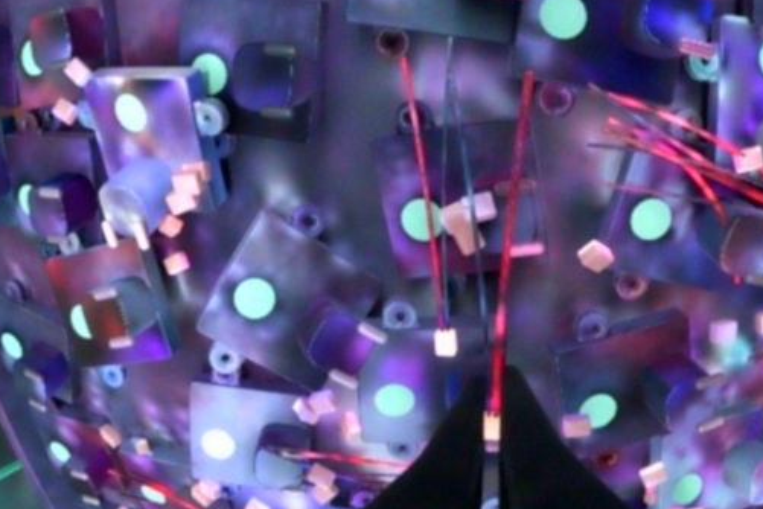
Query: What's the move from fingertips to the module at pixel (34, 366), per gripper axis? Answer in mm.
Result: left 146, down 34, forward 22
